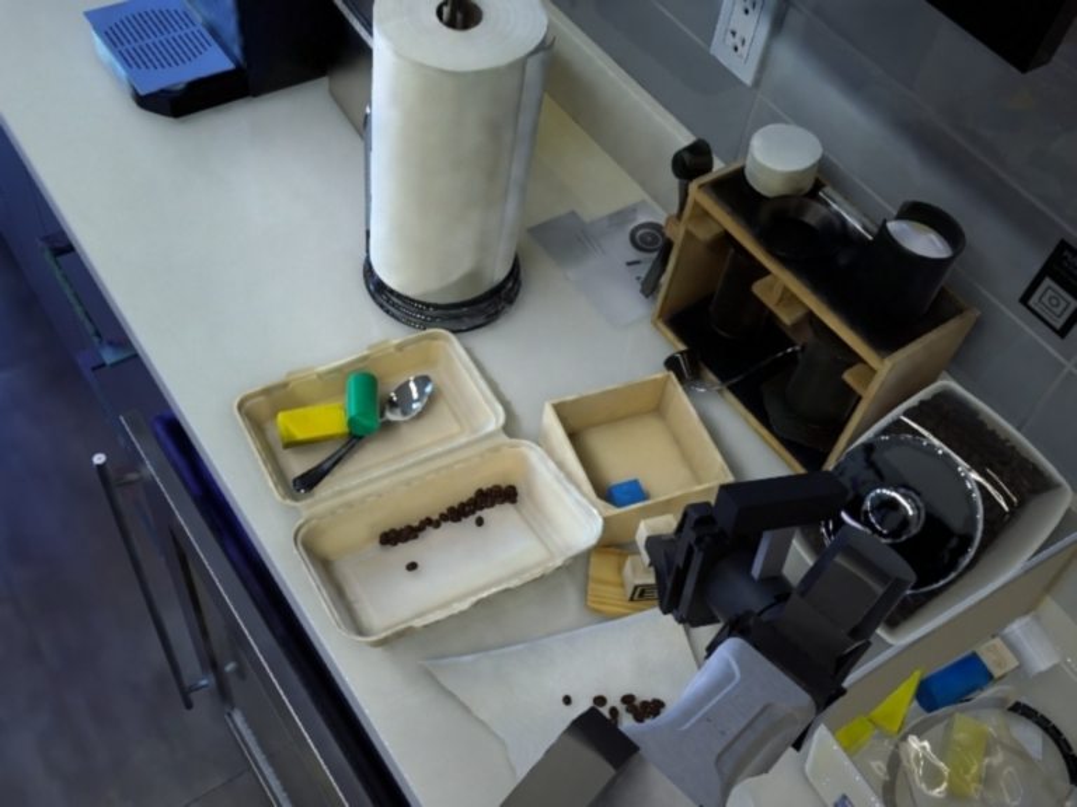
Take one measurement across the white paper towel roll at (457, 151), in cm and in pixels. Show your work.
Real size ~ 14.6 cm
Edge pixels: (371, 150), (532, 152)
Apparent size = sqrt((532 - 371)**2 + (152 - 150)**2) = 161 px
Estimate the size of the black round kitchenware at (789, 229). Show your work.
Real size ~ 8.1 cm
Edge pixels: (754, 229), (842, 229)
Apparent size = 842 - 754 = 88 px
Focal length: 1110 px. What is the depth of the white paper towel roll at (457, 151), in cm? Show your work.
Depth = focal length * real size / apparent size = 1110 * 14.6 / 161 = 100.7 cm
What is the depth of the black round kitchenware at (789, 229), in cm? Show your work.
Depth = focal length * real size / apparent size = 1110 * 8.1 / 88 = 102.2 cm
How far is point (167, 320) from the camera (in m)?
1.106
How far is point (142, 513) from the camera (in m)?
1.654
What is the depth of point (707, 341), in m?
1.153
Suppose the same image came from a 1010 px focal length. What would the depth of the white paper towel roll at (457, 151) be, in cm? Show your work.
Depth = focal length * real size / apparent size = 1010 * 14.6 / 161 = 91.6 cm
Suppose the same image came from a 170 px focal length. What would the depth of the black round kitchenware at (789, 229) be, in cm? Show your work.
Depth = focal length * real size / apparent size = 170 * 8.1 / 88 = 15.6 cm
